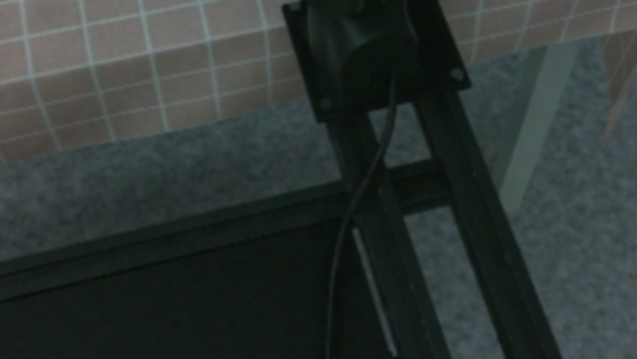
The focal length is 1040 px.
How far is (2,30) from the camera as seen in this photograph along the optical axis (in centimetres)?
83.5

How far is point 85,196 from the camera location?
1.605 metres

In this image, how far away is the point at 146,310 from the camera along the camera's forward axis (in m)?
0.745

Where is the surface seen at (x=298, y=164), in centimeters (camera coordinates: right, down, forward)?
(-3.1, -2.3, 162.9)

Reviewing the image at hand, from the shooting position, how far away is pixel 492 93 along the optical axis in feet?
5.539

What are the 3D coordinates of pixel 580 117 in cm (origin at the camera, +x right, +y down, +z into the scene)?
(42.2, -10.0, 166.8)

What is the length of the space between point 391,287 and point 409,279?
0.046ft

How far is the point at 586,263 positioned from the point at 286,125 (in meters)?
0.509

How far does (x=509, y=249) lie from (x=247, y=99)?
284 millimetres

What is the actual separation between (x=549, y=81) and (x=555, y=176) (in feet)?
1.279

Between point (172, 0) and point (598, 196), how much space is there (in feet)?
3.117

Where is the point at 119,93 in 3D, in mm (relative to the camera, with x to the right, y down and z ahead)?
(-165, -71, 862)

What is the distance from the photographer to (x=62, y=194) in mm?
1606

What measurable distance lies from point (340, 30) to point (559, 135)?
998mm

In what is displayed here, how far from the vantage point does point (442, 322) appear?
1511 millimetres

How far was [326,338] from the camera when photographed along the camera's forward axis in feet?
2.388

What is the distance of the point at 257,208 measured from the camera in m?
0.788

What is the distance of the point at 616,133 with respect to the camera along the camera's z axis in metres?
1.654
